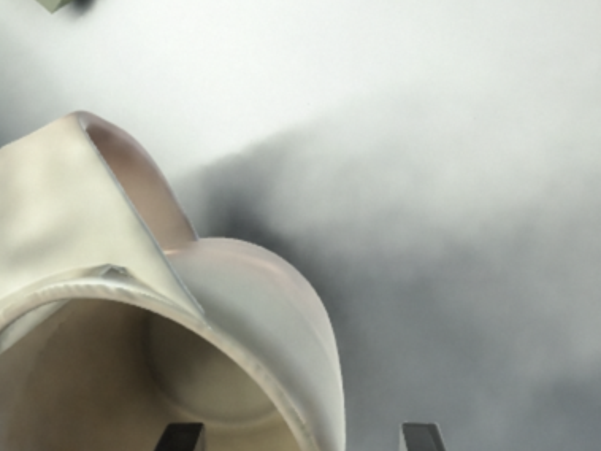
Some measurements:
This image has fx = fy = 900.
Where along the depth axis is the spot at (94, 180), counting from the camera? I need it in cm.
16.9 cm
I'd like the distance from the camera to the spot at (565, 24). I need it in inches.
9.1 in
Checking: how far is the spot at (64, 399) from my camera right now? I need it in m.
0.226 m
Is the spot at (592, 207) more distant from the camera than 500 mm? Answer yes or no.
no
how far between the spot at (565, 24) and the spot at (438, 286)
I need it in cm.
7.8 cm
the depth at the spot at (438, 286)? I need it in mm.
248 mm
